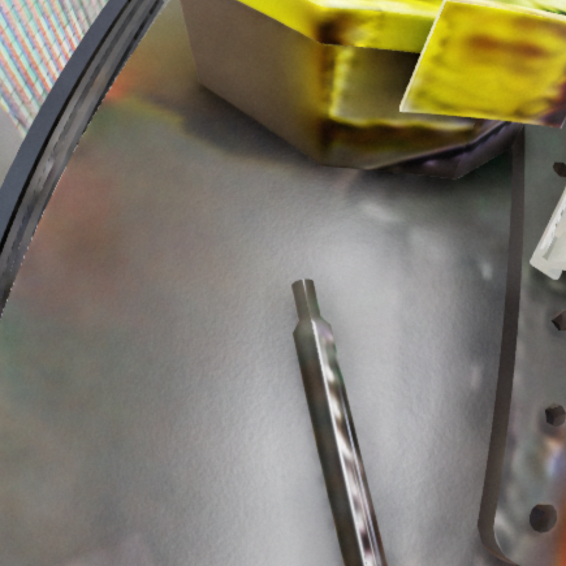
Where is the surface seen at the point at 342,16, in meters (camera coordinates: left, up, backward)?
(-0.011, 0.057, -0.095)

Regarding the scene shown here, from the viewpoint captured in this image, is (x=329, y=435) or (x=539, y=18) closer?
(x=539, y=18)

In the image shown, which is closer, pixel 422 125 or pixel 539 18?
pixel 539 18

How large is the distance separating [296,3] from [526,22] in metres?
0.05

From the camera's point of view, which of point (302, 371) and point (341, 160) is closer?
point (302, 371)

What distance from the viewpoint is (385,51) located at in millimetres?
105

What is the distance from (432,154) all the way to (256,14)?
63 millimetres

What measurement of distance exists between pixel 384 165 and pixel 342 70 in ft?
0.13

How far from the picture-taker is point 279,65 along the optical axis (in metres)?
0.12

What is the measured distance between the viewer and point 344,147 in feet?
0.46

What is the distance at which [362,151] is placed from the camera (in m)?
0.14

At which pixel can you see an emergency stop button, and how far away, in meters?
(350,1), 0.094 meters

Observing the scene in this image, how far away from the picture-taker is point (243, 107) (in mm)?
158

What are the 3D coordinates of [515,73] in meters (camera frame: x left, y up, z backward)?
(-0.049, 0.047, -0.094)

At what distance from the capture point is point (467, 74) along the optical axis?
0.10m

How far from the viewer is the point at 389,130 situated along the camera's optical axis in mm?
130

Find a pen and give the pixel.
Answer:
(329, 397)

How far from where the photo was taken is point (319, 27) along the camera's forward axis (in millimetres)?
100

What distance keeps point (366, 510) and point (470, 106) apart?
97 mm
